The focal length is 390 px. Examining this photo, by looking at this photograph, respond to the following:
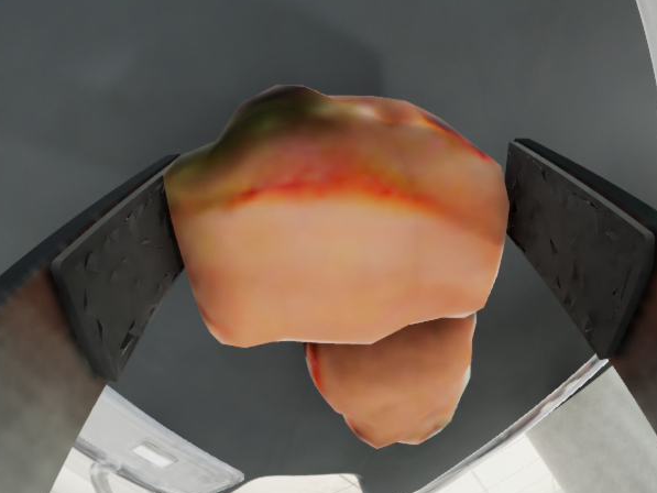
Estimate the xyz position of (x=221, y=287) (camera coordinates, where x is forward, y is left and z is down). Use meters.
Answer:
(0.071, 0.020, 0.008)

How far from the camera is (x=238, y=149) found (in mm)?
66

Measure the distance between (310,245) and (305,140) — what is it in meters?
0.02

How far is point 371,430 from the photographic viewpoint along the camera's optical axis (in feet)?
0.47

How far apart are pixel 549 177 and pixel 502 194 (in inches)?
0.46

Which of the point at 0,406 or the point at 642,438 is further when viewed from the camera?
the point at 642,438

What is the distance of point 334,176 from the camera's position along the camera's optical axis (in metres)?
0.06

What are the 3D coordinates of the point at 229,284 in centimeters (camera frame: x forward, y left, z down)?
(7.0, 1.8, 0.7)

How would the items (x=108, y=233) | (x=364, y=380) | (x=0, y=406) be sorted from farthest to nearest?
(x=364, y=380), (x=108, y=233), (x=0, y=406)

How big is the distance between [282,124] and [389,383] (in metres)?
0.10

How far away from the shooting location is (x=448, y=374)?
0.13 m

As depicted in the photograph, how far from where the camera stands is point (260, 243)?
6.6 cm

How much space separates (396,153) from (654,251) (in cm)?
4.7

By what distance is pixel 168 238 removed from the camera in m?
0.08

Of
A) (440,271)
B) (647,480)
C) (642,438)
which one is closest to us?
(440,271)

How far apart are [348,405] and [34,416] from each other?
10.7 cm

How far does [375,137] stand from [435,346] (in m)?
0.09

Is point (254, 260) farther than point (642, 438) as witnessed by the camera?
No

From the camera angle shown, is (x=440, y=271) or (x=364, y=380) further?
(x=364, y=380)

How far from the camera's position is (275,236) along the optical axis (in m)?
0.07

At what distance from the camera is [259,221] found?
64 millimetres

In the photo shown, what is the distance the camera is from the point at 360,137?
0.215 ft

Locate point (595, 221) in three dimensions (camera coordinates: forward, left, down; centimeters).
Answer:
(5.1, -4.1, -0.4)
